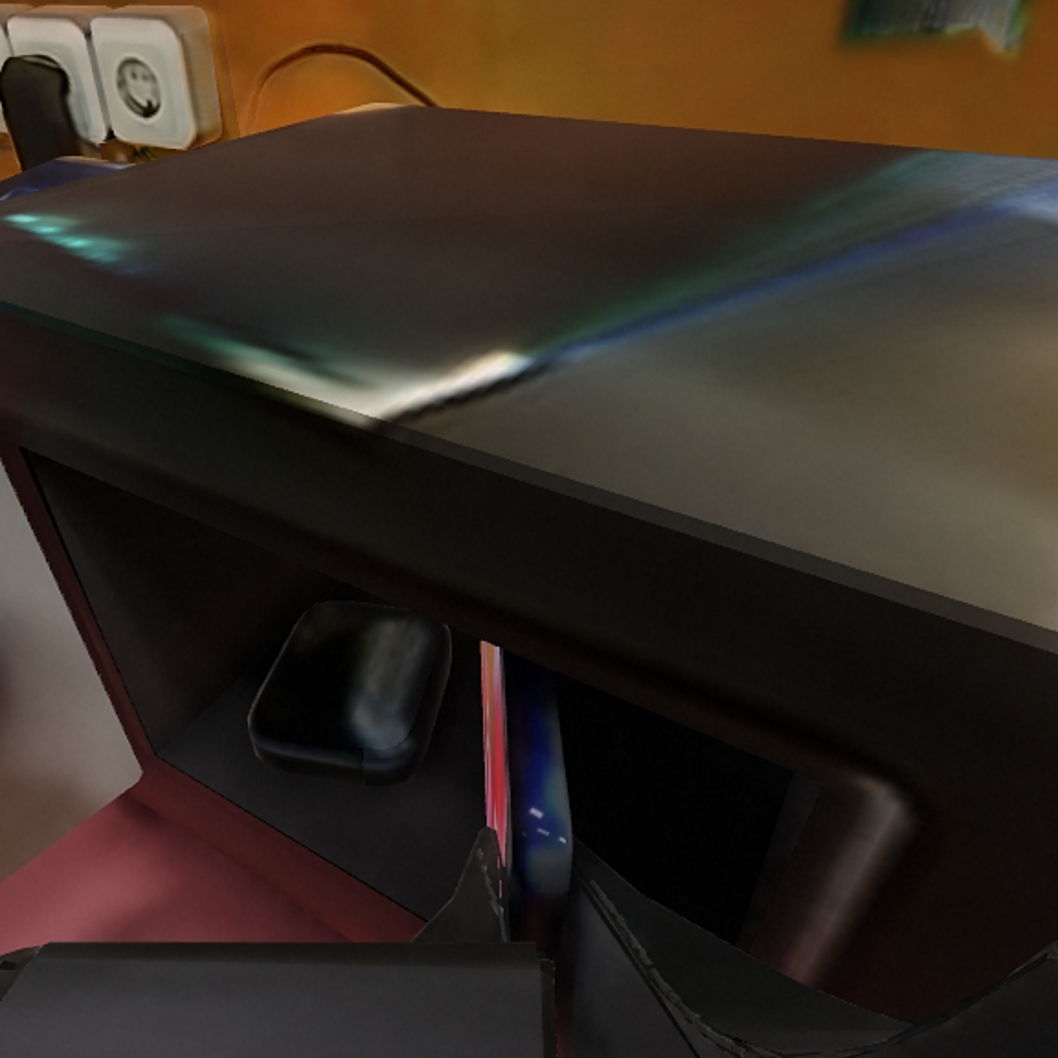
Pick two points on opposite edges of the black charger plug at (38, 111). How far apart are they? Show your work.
Physical span ≈ 5.8 cm
Opposite edges: (5, 122), (80, 99)
Span in pixels = sqrt((80 - 5)^2 + (122 - 99)^2) = 78 px
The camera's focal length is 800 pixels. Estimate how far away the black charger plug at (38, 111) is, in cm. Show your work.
Depth = focal length * physical span / span in pixels = 800 * 5.8 / 78 = 59.5 cm
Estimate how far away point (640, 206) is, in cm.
14.9
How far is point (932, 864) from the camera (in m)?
0.082
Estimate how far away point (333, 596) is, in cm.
24.3
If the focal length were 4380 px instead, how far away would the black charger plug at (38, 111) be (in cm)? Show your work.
Depth = focal length * physical span / span in pixels = 4380 * 5.8 / 78 = 325.7 cm
